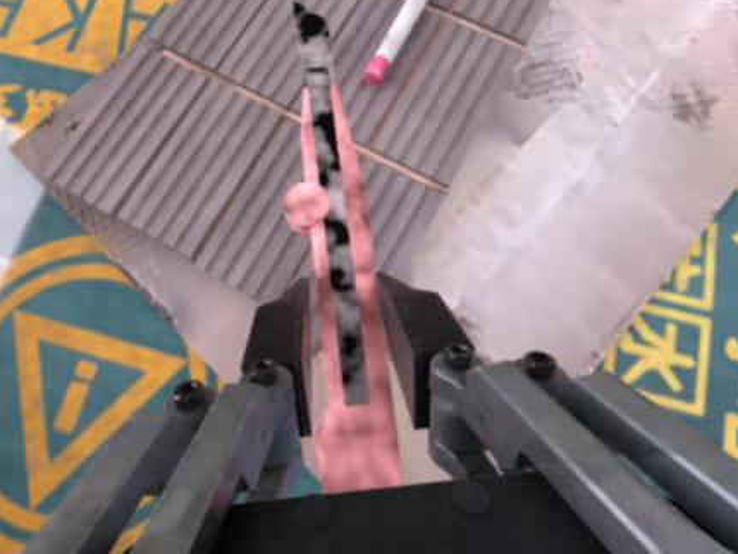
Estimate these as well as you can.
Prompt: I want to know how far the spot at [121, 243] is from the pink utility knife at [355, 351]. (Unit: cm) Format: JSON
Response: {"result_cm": 16.0}

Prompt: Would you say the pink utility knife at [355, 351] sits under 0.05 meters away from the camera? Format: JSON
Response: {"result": false}

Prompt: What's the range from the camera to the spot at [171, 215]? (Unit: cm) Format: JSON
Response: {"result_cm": 19.6}

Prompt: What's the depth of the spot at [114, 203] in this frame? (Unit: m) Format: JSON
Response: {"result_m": 0.195}

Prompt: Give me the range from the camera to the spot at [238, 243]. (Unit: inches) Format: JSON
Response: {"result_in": 7.7}

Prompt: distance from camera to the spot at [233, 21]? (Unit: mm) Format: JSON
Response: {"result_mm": 223}

